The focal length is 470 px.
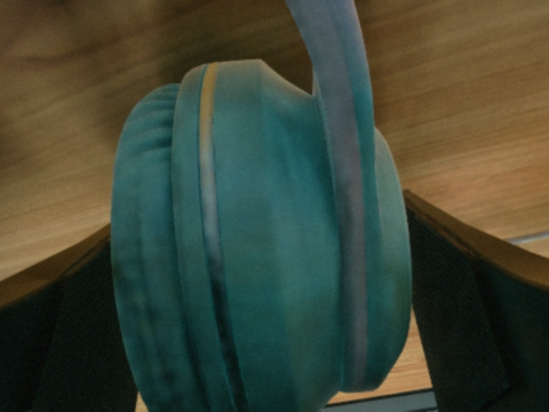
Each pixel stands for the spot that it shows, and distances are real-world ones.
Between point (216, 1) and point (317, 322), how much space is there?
73mm

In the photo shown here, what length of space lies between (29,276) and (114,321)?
0.026m

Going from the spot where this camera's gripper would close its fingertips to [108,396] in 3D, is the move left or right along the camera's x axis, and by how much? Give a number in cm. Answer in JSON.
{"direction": "left", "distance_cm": 3.8}

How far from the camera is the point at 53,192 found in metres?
0.157

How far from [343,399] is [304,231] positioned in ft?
1.144

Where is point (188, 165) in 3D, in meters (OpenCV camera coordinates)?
(-0.013, -0.006, 0.074)

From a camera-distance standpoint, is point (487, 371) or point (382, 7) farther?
point (382, 7)

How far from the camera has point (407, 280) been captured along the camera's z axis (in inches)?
3.38

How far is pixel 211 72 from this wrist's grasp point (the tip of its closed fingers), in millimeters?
59

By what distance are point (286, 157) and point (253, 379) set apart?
3.7 cm

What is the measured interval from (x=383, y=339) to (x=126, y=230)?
48mm

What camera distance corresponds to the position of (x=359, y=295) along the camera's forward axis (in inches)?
3.17

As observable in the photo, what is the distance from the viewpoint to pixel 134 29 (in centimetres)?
11.0

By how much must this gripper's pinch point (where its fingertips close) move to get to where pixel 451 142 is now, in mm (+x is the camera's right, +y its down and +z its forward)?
(55, -15, 0)

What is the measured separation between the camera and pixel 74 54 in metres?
0.115

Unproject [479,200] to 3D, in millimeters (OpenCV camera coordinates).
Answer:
(76, -2, 169)

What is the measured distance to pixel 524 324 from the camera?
7.4 centimetres

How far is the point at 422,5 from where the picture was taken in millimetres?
107

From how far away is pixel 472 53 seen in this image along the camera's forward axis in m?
0.117

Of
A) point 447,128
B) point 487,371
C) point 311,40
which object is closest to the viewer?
point 311,40

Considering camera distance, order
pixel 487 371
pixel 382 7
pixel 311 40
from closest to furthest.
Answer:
pixel 311 40 → pixel 487 371 → pixel 382 7

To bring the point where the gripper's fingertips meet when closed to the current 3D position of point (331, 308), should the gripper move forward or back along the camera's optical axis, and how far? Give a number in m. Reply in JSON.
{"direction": "back", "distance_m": 0.063}

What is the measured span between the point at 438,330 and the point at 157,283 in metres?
0.073

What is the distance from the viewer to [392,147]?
0.474 ft

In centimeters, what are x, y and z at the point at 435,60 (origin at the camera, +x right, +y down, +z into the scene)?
(4.2, -3.8, 11.9)

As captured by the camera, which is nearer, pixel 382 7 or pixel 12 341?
pixel 12 341

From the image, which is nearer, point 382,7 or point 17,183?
point 382,7
